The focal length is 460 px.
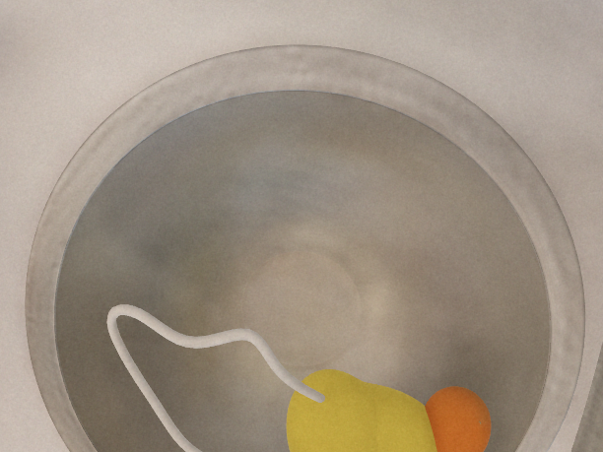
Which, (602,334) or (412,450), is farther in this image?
(602,334)

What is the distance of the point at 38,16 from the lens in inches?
4.26

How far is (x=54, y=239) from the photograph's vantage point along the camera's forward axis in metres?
0.113

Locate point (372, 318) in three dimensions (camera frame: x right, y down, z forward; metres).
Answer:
(0.027, 0.035, 0.167)

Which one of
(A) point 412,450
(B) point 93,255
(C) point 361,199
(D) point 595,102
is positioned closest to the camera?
(A) point 412,450

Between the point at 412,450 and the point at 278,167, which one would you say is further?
the point at 278,167

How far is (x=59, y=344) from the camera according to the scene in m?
0.119

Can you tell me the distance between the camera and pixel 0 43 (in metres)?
0.110

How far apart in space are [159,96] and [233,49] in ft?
0.069

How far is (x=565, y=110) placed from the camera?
0.101m

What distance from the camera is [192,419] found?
156 mm

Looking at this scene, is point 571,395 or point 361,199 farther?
point 361,199

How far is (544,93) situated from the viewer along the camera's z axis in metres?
0.101

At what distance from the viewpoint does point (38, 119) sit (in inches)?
4.39

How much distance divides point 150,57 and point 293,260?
9.0 centimetres

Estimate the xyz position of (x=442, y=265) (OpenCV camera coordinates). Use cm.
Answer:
(4.7, 1.3, 14.6)

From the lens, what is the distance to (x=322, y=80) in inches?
4.09

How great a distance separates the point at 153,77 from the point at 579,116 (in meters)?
0.110

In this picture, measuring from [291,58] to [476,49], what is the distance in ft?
0.148

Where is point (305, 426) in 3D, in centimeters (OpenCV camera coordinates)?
(0.0, 3.5, 7.4)

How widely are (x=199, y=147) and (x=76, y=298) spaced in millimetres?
58

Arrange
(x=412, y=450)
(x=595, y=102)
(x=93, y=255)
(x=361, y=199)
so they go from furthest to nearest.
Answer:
1. (x=361, y=199)
2. (x=93, y=255)
3. (x=595, y=102)
4. (x=412, y=450)

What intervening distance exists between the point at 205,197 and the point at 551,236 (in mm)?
106
